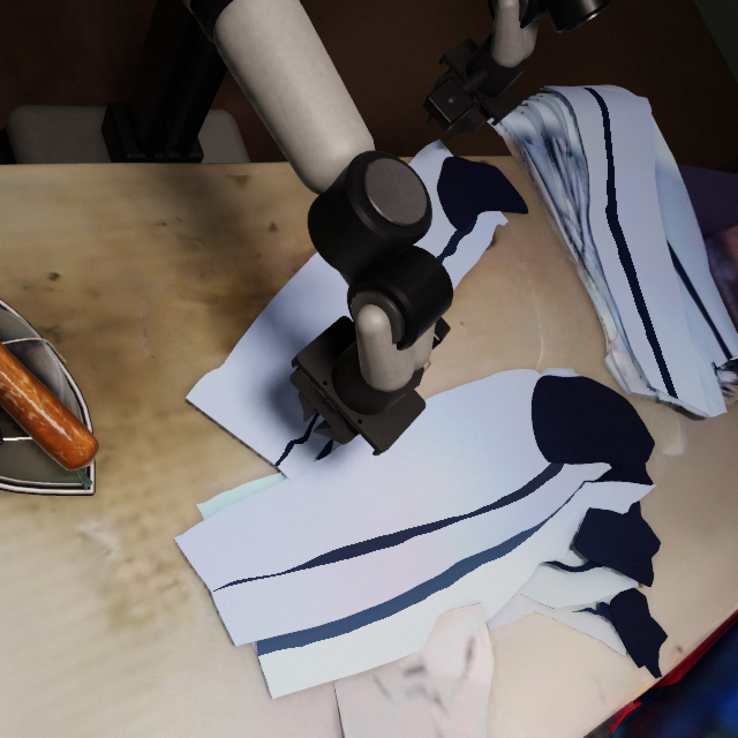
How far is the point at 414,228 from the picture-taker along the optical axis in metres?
0.430

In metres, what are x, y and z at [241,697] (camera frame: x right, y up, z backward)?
(-0.109, -0.280, -0.597)

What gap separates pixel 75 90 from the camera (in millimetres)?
1612

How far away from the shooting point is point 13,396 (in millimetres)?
506

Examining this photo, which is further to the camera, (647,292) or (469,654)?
(647,292)

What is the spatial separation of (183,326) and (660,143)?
852mm

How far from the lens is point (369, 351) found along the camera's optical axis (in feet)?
1.529

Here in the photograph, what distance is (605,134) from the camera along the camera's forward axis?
107.6cm

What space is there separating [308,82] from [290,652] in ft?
1.540

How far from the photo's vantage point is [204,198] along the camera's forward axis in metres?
0.756

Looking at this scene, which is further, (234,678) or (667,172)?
(667,172)

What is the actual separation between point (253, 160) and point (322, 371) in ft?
4.526

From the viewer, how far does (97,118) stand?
1389 mm

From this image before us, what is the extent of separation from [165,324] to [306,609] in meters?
0.301

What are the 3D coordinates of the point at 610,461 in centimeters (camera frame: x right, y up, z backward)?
(30.9, -11.9, -89.6)

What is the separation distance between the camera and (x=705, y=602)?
2.971 feet
